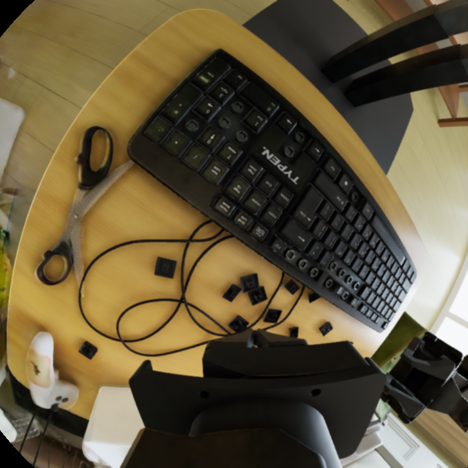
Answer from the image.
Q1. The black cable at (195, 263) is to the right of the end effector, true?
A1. nope

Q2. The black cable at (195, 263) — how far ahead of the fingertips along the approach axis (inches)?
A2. 1.3 in from the fingertips.

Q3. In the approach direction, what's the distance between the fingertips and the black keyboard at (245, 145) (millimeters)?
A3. About 18 mm.

